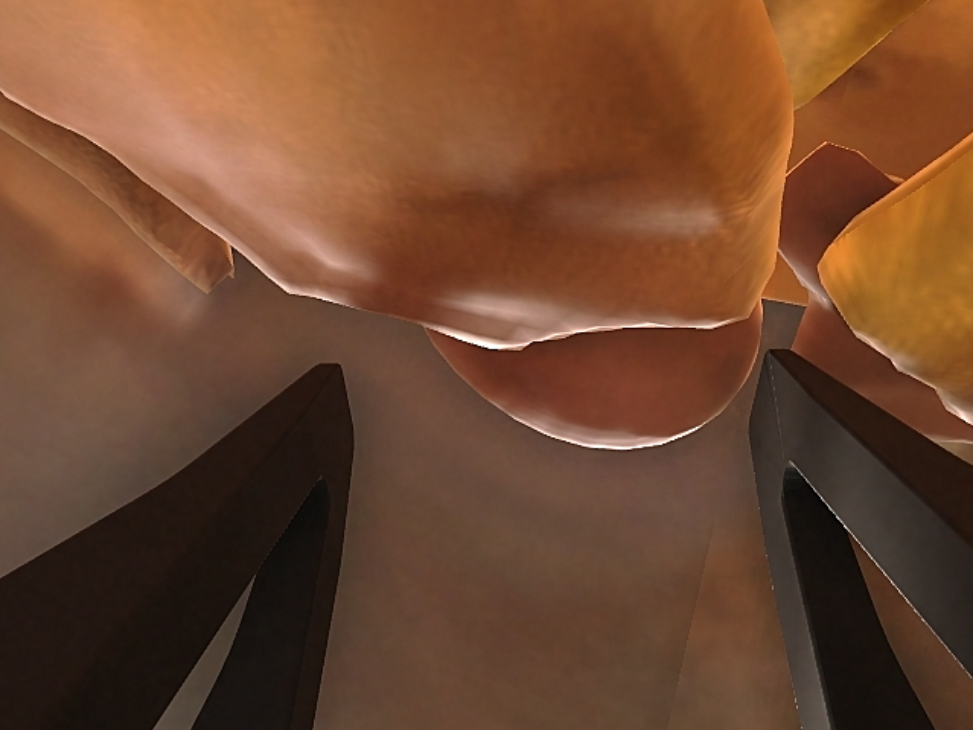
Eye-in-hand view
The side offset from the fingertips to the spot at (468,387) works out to 1.2 centimetres to the left.
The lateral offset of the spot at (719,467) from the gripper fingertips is 2.6 centimetres to the right.
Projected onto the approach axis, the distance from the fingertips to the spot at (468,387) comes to 1.4 centimetres.
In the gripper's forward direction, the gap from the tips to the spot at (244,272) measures 1.3 centimetres.
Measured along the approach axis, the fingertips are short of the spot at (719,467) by 0.6 centimetres.
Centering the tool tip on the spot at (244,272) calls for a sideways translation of 4.1 centimetres to the left.
